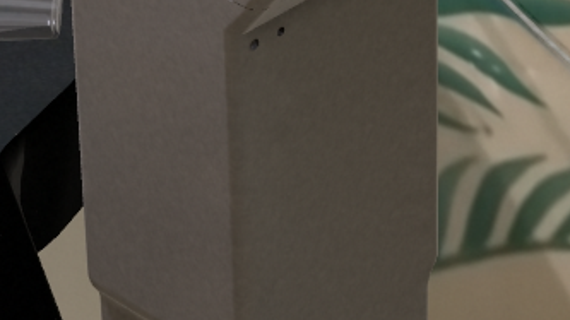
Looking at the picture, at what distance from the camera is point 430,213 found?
9.386ft

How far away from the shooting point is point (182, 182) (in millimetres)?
2745

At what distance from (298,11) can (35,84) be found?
0.72 meters

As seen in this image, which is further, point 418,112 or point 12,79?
point 12,79

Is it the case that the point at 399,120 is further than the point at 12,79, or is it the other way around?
the point at 12,79

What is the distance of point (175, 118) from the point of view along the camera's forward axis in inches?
107.10

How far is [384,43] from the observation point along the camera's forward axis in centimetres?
274.9

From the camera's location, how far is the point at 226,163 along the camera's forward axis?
2.70 m

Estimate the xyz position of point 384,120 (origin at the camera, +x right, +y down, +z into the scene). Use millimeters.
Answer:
(64, -25, 2783)

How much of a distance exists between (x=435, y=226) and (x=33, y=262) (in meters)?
0.53

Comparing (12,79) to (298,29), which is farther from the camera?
(12,79)

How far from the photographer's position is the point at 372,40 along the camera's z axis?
2.74 metres

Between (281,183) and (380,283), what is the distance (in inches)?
6.01

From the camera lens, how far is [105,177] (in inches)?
110.52

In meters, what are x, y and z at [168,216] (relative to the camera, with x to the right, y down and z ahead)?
(-0.075, 0.036, 2.773)

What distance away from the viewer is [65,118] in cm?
337.0

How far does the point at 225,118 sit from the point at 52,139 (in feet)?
2.29
